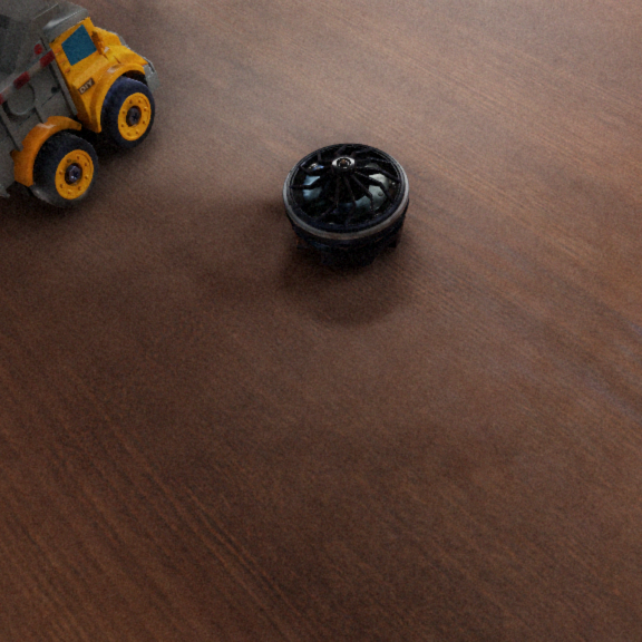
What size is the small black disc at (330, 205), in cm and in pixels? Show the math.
Physical span ≈ 4.9 cm
Edge pixels: (284, 205), (407, 205)
Span in the image = 407 − 284 = 123 px
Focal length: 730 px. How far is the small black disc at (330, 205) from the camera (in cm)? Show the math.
Distance = focal length × physical span / span in the image = 730 × 4.9 / 123 = 29.1 cm
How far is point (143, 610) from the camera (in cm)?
23.1
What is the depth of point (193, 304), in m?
0.298
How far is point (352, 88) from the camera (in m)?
0.367
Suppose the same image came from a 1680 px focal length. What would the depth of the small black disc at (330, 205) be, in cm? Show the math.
Distance = focal length × physical span / span in the image = 1680 × 4.9 / 123 = 66.9 cm
